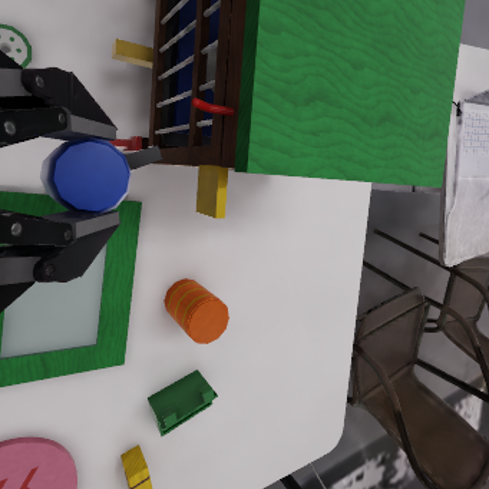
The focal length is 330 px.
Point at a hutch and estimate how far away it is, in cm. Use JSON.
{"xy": [337, 103], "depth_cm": 18.7}
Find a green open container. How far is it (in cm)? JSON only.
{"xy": [167, 409], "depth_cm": 34.6}
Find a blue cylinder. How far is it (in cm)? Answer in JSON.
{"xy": [93, 184], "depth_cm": 14.3}
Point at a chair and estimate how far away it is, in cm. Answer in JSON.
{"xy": [425, 428], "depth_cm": 124.8}
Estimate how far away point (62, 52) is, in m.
0.298
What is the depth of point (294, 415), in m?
0.516
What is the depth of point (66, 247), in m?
0.124
